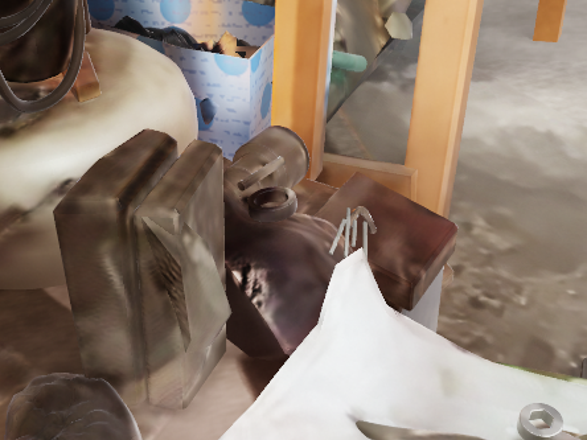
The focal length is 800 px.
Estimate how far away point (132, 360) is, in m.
0.593
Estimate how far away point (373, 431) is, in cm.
44.3
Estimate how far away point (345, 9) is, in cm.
125.9
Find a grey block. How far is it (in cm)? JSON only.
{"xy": [173, 278], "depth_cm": 52.7}
